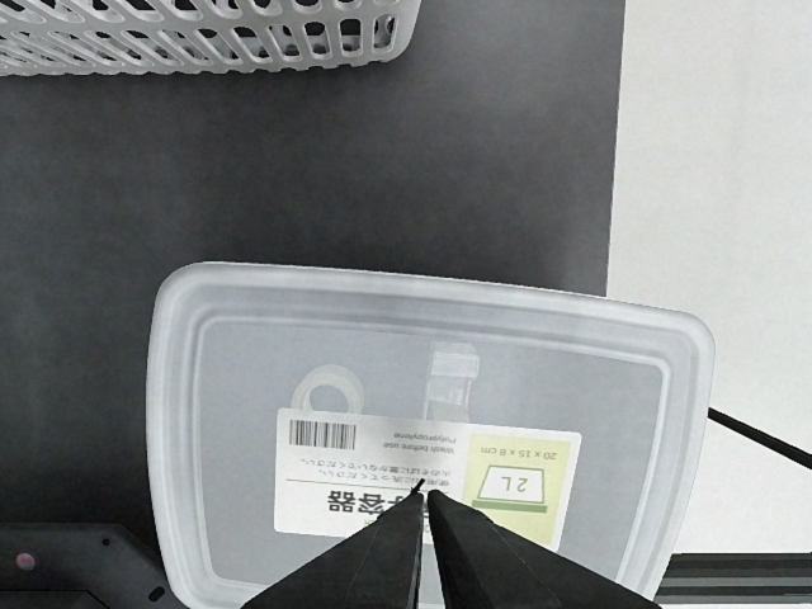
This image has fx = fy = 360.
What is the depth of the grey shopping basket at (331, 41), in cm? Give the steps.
Physical size ≈ 17.2 cm
Edge pixels: (6, 38), (410, 38)
Apparent size = 410 − 6 = 404 px
Distance from the camera = focal length × physical size / apparent size = 360 × 17.2 / 404 = 15.3 cm
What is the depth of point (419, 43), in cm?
20.3
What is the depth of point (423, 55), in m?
0.204
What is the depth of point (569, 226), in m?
0.214
